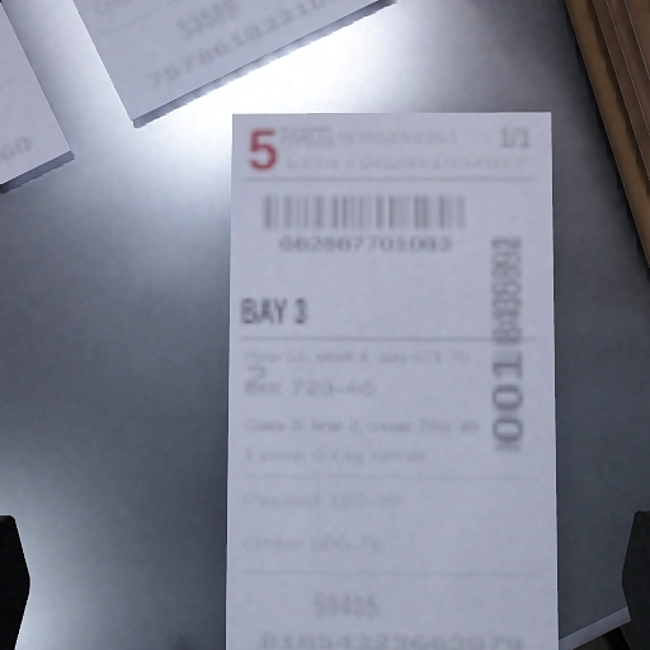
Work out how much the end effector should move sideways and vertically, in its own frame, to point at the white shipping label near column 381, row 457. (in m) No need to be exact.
The alignment correction needed for the white shipping label near column 381, row 457 in the gripper's frame is 0.01 m right and 0.03 m down.
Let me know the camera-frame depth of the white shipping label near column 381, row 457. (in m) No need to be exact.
The camera is 0.18 m from the white shipping label near column 381, row 457.
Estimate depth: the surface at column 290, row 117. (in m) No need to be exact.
0.18 m or so.
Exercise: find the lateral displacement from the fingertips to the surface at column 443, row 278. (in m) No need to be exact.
Estimate: 0.03 m right.
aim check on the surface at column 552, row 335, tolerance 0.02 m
no
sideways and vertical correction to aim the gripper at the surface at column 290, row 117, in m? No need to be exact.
0.01 m left and 0.04 m up, then it's aligned.
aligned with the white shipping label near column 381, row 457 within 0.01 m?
no
